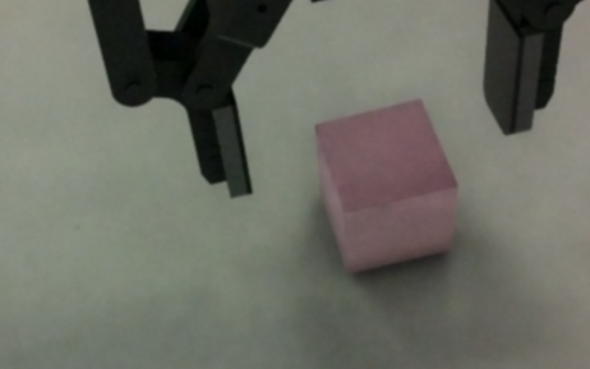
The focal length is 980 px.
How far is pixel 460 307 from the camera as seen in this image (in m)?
0.308

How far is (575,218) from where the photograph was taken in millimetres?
325

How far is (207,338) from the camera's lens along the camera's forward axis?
0.306 m

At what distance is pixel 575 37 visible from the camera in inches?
14.57

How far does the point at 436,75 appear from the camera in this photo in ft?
1.195

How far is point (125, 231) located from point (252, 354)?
6.5cm

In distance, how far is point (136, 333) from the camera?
0.308m

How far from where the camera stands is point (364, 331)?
1.001 feet

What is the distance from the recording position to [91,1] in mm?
233

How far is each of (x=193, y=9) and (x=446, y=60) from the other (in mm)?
131

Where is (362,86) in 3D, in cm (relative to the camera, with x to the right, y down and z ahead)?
(2.3, -3.5, 36.4)

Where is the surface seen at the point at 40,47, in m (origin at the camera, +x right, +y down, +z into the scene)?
(-0.102, -0.055, 0.387)

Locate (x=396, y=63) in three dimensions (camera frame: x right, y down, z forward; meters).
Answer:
(0.036, -0.044, 0.369)

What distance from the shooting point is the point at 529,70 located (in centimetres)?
28.2

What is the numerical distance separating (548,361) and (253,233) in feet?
0.327
